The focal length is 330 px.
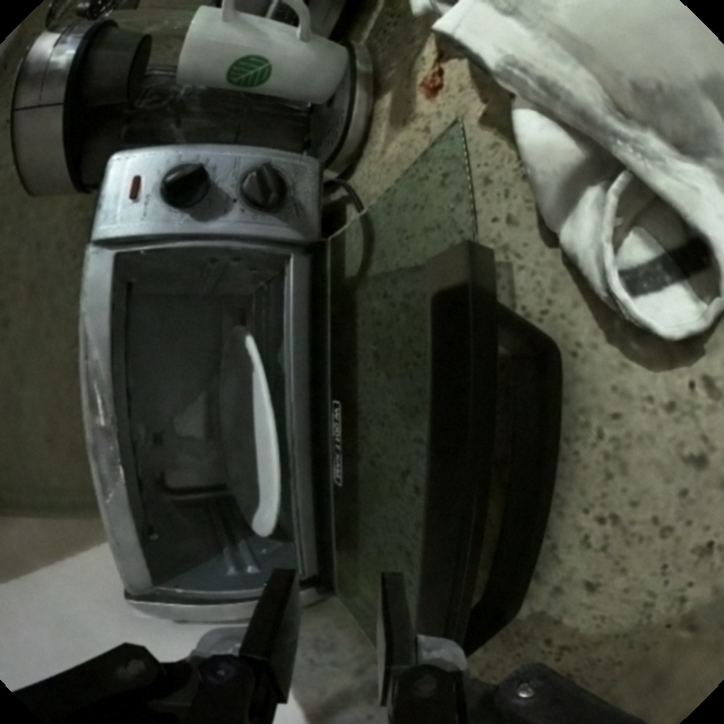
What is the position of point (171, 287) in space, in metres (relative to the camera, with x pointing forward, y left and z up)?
(0.326, 0.215, 0.084)

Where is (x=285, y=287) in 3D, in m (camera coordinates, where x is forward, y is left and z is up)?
(0.243, 0.058, 0.056)

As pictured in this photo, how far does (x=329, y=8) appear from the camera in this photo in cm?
23.3

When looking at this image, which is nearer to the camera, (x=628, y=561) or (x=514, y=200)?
(x=628, y=561)

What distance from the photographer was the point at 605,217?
81mm

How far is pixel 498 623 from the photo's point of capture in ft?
0.374

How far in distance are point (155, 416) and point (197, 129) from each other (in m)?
0.345

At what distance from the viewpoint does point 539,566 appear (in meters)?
0.121

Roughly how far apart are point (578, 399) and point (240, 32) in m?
0.347

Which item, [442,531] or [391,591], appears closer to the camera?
[391,591]

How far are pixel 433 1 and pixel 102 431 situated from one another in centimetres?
34.1

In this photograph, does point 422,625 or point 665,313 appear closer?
point 665,313

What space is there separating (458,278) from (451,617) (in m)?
0.115

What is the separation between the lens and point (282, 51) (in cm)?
19.0

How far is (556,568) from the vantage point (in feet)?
0.369

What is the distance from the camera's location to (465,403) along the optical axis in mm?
89

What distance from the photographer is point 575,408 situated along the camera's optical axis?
0.114 metres
